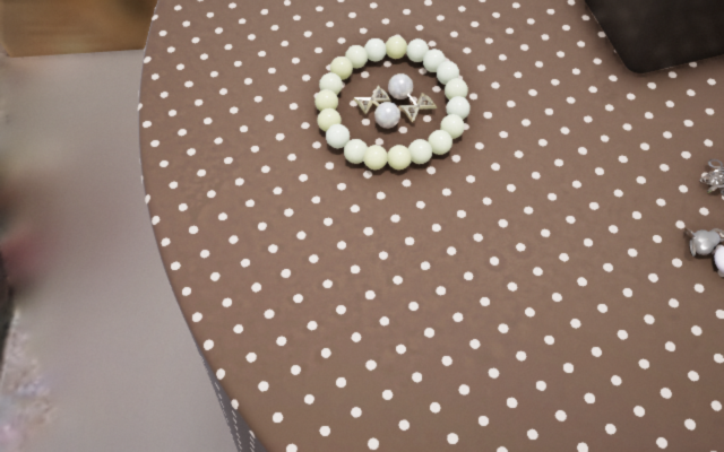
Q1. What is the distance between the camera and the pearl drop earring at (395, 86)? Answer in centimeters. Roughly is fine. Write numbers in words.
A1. thirty-one centimetres

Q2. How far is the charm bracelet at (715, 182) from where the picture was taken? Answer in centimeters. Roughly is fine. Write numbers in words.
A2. twenty-eight centimetres

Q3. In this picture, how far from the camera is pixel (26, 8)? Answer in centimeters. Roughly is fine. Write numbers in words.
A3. one hundred twenty-two centimetres

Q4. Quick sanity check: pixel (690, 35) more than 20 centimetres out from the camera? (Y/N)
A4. Y

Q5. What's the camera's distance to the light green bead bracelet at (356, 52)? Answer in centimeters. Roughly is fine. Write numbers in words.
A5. thirty-two centimetres

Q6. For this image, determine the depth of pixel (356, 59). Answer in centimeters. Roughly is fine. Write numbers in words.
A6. thirty-two centimetres

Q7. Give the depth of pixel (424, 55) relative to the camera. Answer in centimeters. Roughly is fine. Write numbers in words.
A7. thirty-two centimetres

